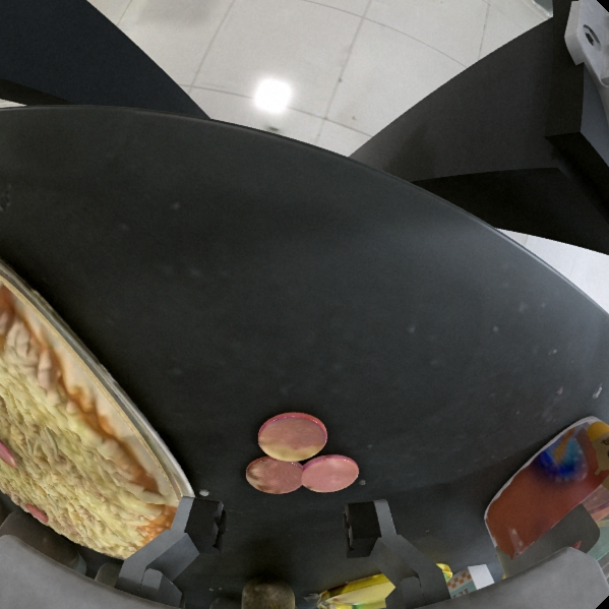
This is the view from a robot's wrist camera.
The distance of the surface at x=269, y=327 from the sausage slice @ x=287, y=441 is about 0.062 meters.
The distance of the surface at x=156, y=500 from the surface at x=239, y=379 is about 0.107 meters.
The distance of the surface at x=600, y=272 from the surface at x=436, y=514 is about 1.797 meters.
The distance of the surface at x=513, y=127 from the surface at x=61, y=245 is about 0.276 meters.
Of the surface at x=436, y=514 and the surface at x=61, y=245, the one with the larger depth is the surface at x=436, y=514.
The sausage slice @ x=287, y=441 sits 0.137 meters from the camera.
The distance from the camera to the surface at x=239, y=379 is 0.129 meters.
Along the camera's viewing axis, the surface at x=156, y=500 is 0.137 meters out.
